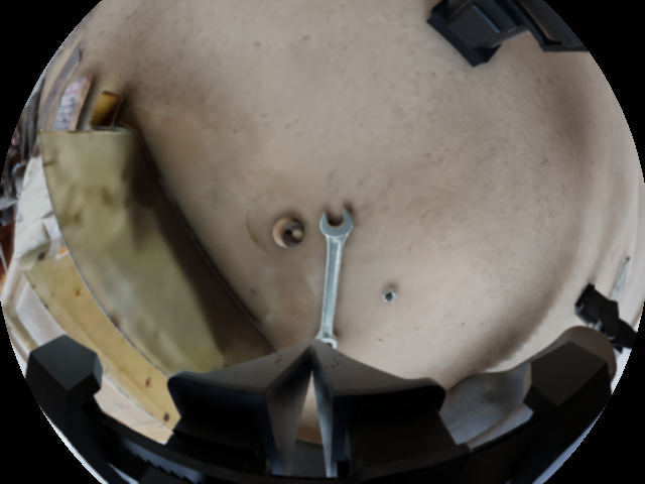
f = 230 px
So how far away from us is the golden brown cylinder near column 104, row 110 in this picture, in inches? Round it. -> Roughly 4 in from the viewpoint.
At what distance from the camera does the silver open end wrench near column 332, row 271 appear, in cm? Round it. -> Approximately 19 cm.
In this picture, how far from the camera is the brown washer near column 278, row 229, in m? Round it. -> 0.18 m.
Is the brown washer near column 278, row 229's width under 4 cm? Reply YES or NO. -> YES
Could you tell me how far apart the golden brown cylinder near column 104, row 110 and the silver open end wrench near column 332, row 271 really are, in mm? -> approx 270 mm
